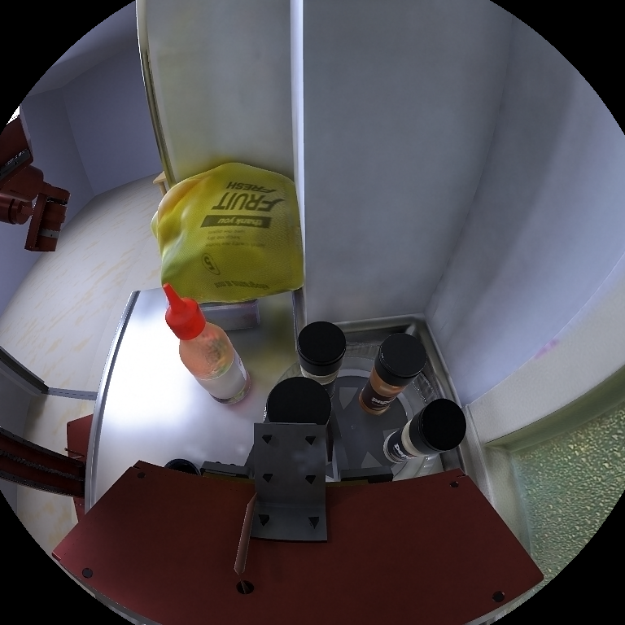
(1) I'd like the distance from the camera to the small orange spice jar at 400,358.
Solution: Approx. 18.4cm
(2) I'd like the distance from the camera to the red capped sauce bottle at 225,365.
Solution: Approx. 22.8cm
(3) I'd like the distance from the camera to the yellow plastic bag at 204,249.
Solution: Approx. 22.1cm
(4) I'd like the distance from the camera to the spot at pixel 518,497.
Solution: Approx. 14.4cm
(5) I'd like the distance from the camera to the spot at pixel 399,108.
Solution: Approx. 12.6cm
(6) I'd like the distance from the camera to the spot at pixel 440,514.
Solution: Approx. 6.3cm
